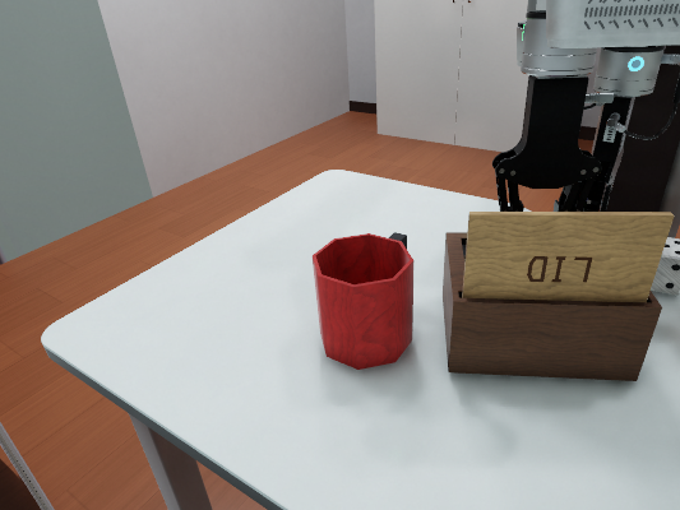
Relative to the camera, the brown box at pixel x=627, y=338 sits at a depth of 16.4 inches.
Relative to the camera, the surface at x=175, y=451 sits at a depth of 25.5 inches.
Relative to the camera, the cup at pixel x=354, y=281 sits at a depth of 20.8 inches.
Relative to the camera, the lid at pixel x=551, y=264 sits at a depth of 15.6 inches.
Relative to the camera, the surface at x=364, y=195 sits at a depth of 32.6 inches.
